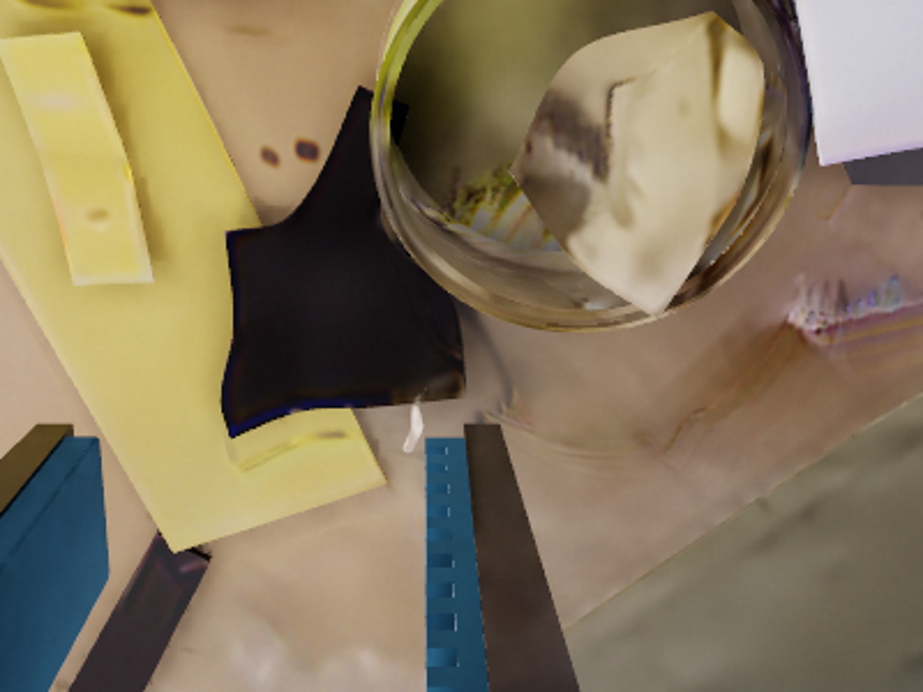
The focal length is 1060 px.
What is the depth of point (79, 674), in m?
0.33
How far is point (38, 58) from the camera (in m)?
0.24
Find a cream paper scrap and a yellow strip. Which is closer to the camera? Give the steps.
Cream paper scrap: pixel (614, 201), depth: about 22.0 cm
Yellow strip: pixel (65, 116), depth: about 25.2 cm
Comparison: 22.0 < 25.2
Answer: cream paper scrap
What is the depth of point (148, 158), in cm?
26.0
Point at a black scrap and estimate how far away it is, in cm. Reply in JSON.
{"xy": [321, 296], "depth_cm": 26.9}
